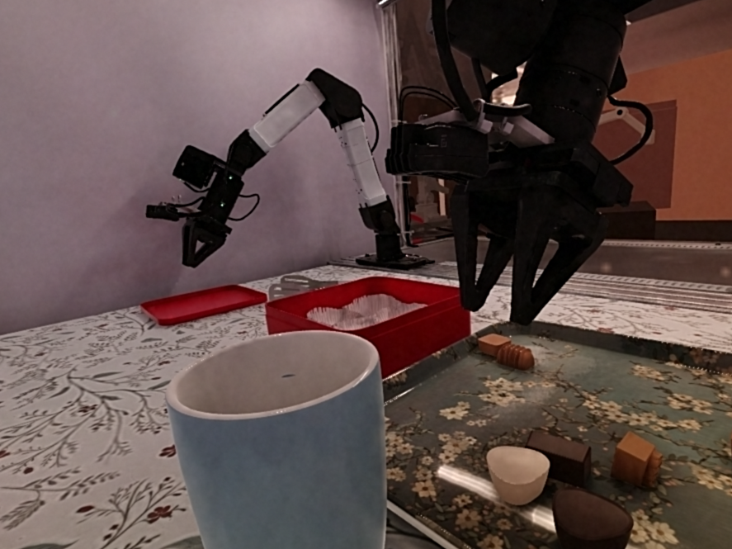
Prompt: Can you tell how far the light brown square chocolate at pixel (628, 459) is from the camera? I need it in mm.
Response: 215

Prompt: Looking at this photo, is the dark chocolate block at pixel (574, 470) farther from the camera than the dark rounded triangular chocolate at pixel (582, 537)?
Response: yes

Prompt: I'm wondering how far the blue mug at pixel (298, 500) is from the white chocolate at pixel (523, 466). I need it in mm.
Response: 143

Prompt: Guess how far the white chocolate at pixel (523, 466) is from the lens. I need it in mm.
Response: 220

Prompt: Hey, which is nearer the camera, the red box lid at pixel (186, 302) or the spot at pixel (498, 118)?
Response: spot at pixel (498, 118)

Prompt: what is distance between the red box lid at pixel (186, 302) and the dark rounded triangular chocolate at pixel (582, 537)
I need it in mm.
Response: 790

Prompt: Report the point-to-point distance between the light brown square chocolate at pixel (628, 459) and the dark chocolate block at pixel (574, 470). I need it in mm.
Response: 30

Prompt: Can you measure the spot at pixel (581, 236) to the spot at pixel (70, 230)? I need it in mm.
Response: 907

